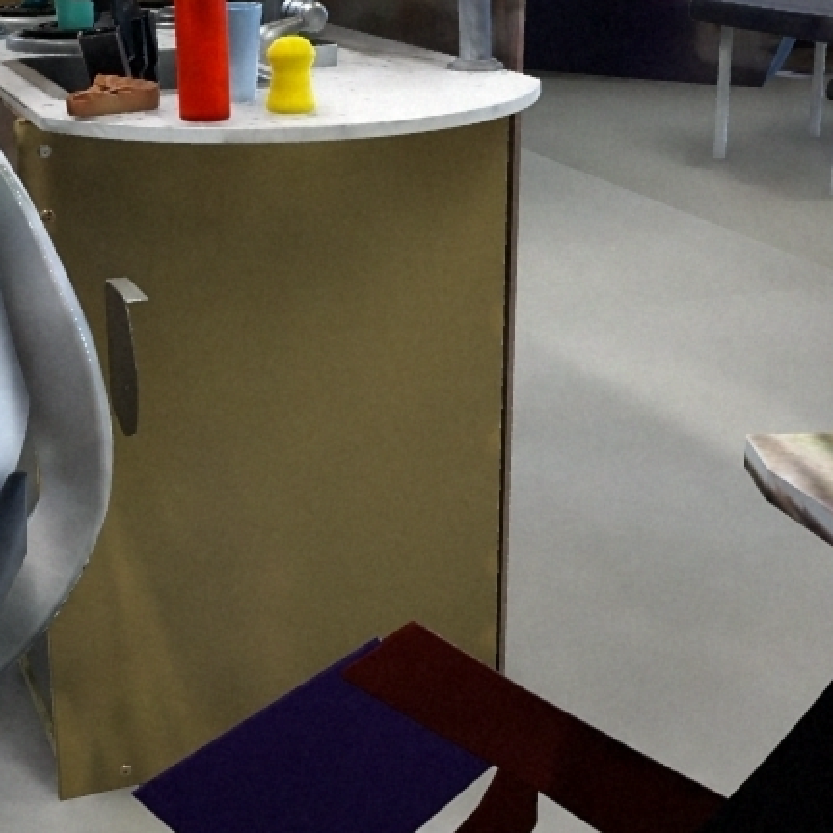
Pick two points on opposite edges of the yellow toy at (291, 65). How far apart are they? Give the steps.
Real size ~ 5.1 cm
Edges: (291, 37), (291, 113)
Size in pixels = 113 - 37 = 76 px
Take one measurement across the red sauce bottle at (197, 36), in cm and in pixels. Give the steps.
Real size ~ 3.4 cm
Edges: (175, 37), (227, 35)
Size in pixels = sqrt((227 - 175)**2 + (37 - 35)**2) = 52 px
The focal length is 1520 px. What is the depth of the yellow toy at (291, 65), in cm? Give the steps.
Depth = focal length * real size / size in pixels = 1520 * 5.1 / 76 = 102.0 cm
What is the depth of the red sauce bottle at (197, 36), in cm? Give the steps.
Depth = focal length * real size / size in pixels = 1520 * 3.4 / 52 = 99.4 cm
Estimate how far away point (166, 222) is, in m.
1.128
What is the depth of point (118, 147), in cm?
110.2
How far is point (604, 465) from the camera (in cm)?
184.2
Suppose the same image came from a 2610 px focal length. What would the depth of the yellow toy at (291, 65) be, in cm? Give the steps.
Depth = focal length * real size / size in pixels = 2610 * 5.1 / 76 = 175.1 cm
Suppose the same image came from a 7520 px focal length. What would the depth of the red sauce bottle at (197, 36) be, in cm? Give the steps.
Depth = focal length * real size / size in pixels = 7520 * 3.4 / 52 = 491.7 cm
